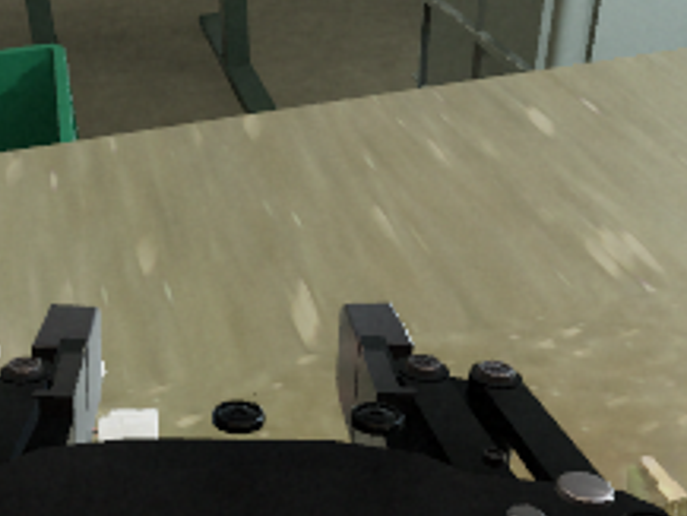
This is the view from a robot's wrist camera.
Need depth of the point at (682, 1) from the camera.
1207 millimeters

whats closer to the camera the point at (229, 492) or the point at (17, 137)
The point at (229, 492)

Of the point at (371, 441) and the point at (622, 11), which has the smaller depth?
The point at (371, 441)

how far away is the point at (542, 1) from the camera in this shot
1162 millimeters

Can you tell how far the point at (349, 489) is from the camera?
105 millimeters

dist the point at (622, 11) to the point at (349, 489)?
1165 millimeters

